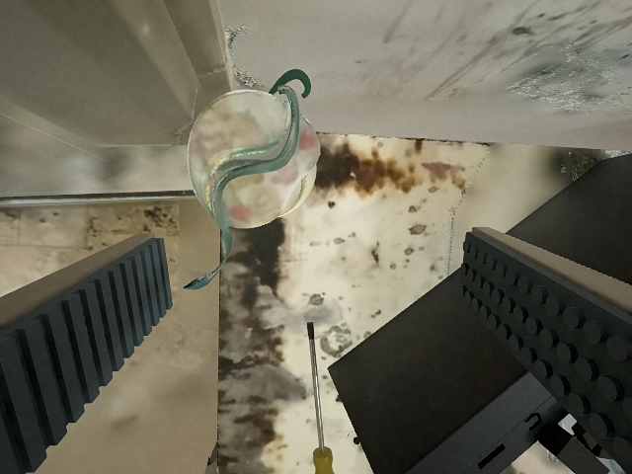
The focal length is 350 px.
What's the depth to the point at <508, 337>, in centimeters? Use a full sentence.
The camera is separated from the point at <508, 337> by 7.0 cm.

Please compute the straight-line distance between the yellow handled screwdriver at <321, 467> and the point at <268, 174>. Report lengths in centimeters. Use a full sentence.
As the crow flies, the yellow handled screwdriver at <321, 467> to the point at <268, 174> is 29.0 cm.

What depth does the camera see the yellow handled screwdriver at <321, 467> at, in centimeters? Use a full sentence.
The depth of the yellow handled screwdriver at <321, 467> is 33.8 cm.

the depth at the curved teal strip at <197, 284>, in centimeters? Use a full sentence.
The camera depth at the curved teal strip at <197, 284> is 25.7 cm.

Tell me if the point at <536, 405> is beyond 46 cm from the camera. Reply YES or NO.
NO

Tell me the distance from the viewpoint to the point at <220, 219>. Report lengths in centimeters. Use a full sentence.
The depth of the point at <220, 219> is 22.3 cm.

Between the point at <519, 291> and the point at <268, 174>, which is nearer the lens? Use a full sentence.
Comparing the point at <268, 174> with the point at <519, 291>, the nearer to the camera is the point at <519, 291>.

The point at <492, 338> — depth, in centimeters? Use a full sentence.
Relative to the camera, the point at <492, 338> sits at a depth of 24.1 cm.

